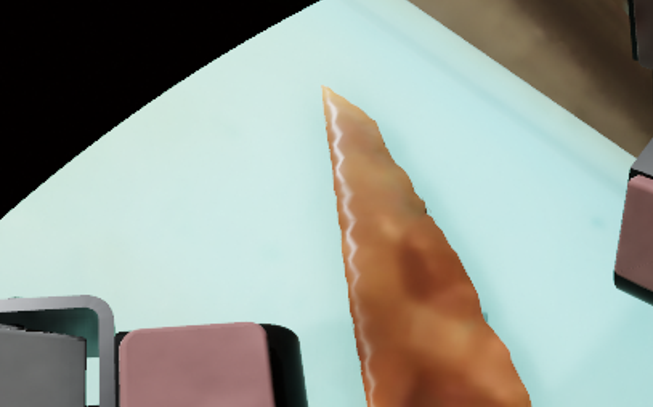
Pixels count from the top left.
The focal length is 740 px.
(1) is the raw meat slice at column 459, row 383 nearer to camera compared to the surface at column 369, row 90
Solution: Yes
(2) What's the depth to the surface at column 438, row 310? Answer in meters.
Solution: 0.156 m
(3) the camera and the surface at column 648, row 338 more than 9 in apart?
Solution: No
